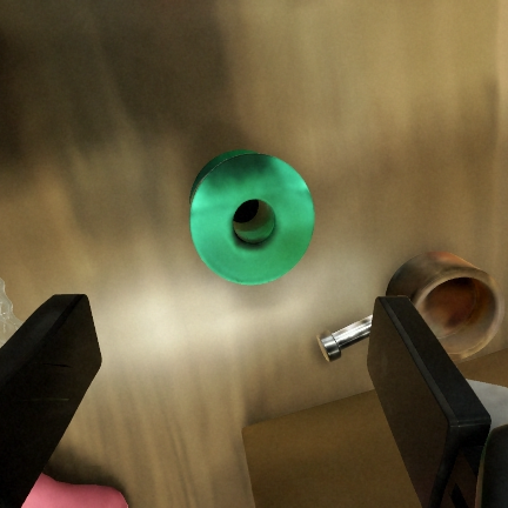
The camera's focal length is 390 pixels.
Q: Would a 30mm slot accommodate the green tape spool at (269, 184) widthwise? (Y/N)
A: N
Q: distance camera the green tape spool at (269, 184)
In mm, please. Answer in a sentence.
A: The z-distance from the camera to the green tape spool at (269, 184) is 143mm.
Q: what depth is the metal bolt at (331, 349) at
In mm, please. Answer in a sentence.
A: Seen from the camera, the metal bolt at (331, 349) lies at a depth of 194mm.
Q: distance from the green tape spool at (269, 184) to the metal bolt at (331, 349), in mm? Answer in a sentence.
A: The green tape spool at (269, 184) and the metal bolt at (331, 349) sit about 95mm from each other.
